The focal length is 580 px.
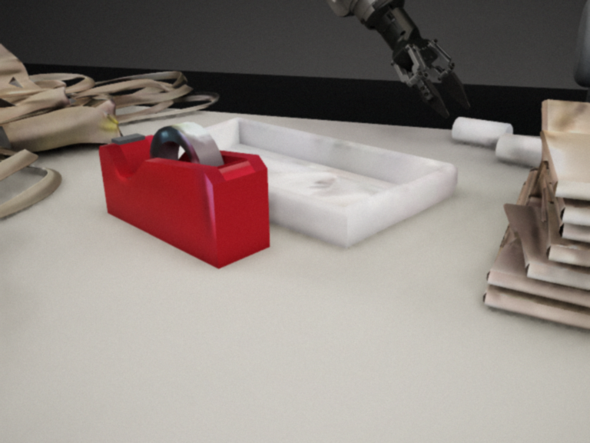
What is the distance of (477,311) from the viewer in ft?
1.407

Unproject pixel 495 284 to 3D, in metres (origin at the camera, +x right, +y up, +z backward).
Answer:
(0.146, -0.046, -0.422)

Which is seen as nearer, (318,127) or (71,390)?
(71,390)

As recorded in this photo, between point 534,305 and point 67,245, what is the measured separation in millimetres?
405

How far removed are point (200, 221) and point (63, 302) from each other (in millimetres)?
125

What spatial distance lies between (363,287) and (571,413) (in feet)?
0.584

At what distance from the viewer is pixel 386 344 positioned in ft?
1.283

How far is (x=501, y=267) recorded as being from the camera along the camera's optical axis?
430 mm

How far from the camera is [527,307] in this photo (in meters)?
0.414

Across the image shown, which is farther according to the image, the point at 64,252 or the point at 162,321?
the point at 64,252

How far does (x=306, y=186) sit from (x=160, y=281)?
253mm

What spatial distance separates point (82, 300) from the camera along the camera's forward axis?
0.450 metres

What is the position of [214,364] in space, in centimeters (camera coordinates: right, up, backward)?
(-5.2, -9.2, -37.4)

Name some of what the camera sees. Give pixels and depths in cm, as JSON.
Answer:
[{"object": "shallow white tray", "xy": [323, 180], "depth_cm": 69.9}, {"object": "red tape dispenser", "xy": [157, 193], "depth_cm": 53.1}, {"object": "tote", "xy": [38, 194], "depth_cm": 65.0}, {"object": "white cylinder", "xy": [488, 134], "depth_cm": 81.6}]

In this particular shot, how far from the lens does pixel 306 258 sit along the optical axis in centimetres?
51.1

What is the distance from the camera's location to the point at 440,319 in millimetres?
419

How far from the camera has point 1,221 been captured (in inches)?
23.58

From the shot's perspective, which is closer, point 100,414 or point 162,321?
point 100,414
